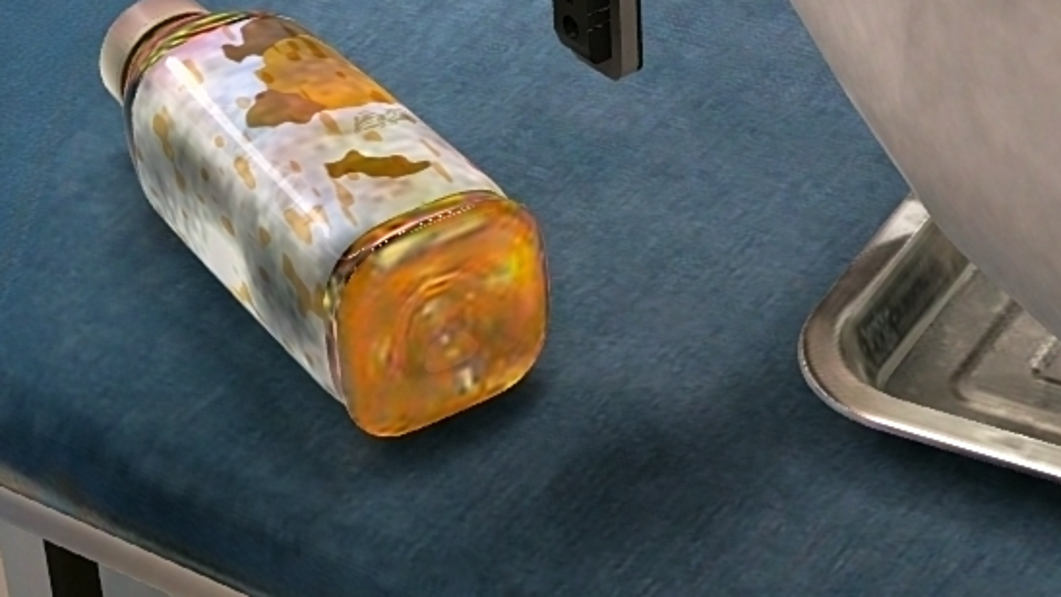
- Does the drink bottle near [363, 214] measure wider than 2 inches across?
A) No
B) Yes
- B
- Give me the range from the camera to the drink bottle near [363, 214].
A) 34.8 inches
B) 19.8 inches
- A
